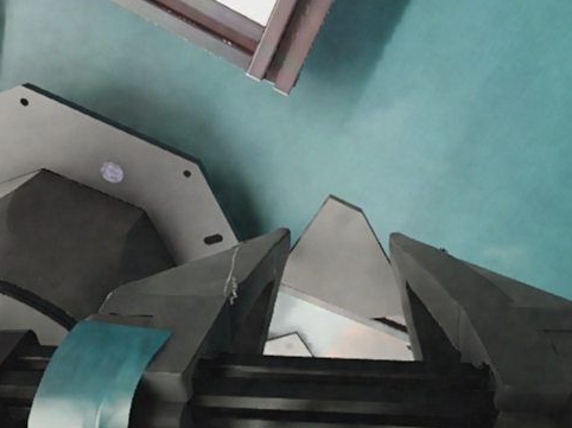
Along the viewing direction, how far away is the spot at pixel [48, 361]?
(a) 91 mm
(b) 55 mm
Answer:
(a)
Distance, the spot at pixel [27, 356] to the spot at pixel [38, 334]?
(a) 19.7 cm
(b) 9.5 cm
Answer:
(b)
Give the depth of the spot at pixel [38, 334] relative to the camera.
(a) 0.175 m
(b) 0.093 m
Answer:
(a)
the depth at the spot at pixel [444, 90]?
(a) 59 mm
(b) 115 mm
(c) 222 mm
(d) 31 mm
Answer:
(c)
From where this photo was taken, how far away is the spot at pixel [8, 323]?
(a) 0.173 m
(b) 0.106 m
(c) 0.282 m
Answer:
(a)
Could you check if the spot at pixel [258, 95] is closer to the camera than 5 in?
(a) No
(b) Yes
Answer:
(a)
